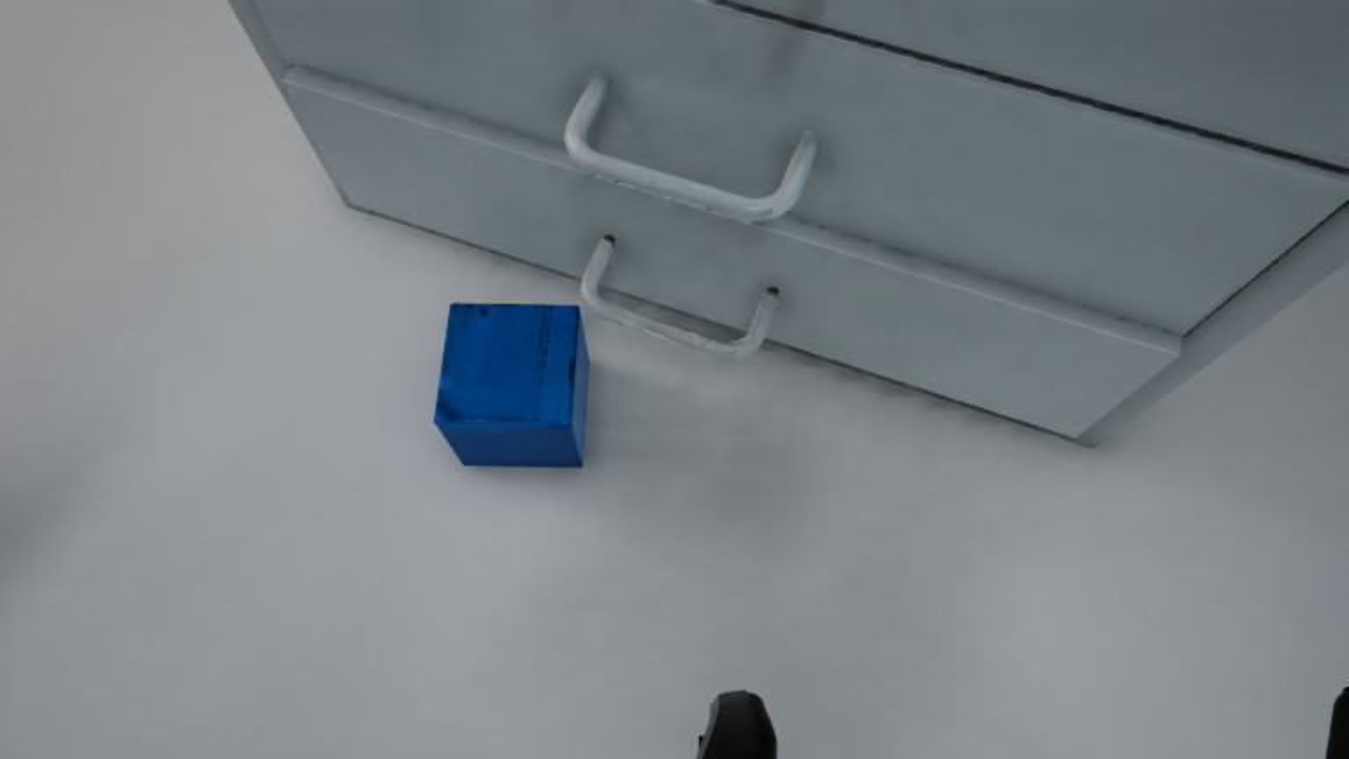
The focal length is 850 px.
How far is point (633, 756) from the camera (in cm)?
29.6
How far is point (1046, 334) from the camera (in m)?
0.27
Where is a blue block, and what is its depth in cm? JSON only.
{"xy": [506, 369], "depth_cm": 30.4}
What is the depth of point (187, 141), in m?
0.40
